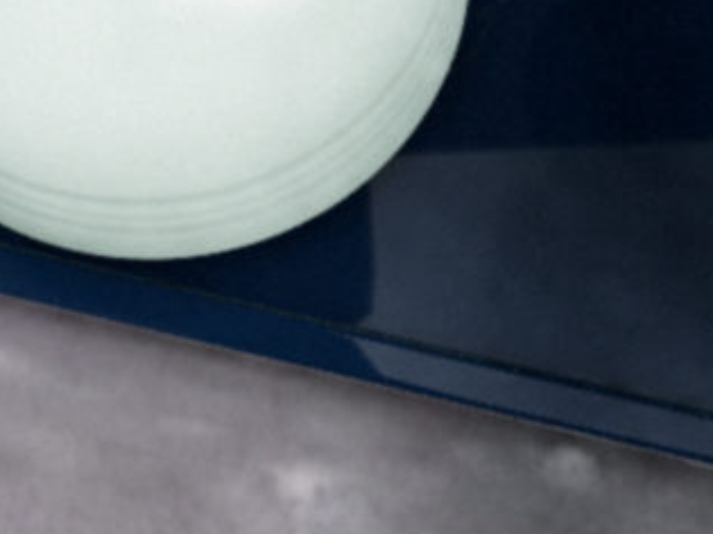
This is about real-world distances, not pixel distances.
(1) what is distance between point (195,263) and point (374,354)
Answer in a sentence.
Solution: The actual distance between point (195,263) and point (374,354) is close to 4.2 centimeters.
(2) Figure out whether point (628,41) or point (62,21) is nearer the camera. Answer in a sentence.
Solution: Of point (62,21) and point (628,41), the one in front from the camera's view is point (62,21).
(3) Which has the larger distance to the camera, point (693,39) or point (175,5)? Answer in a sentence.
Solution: Measured from the camera, the farther of point (693,39) and point (175,5) is point (693,39).
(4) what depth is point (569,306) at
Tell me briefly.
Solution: In camera coordinates, point (569,306) has a depth of 25.1 centimeters.
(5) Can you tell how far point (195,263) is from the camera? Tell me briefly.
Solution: By my estimate, point (195,263) is 24.8 centimeters from the camera.
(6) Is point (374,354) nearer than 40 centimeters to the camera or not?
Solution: yes
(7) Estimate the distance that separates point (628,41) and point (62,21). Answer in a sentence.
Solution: A string stretched from point (628,41) to point (62,21) would measure 12.8 centimeters.
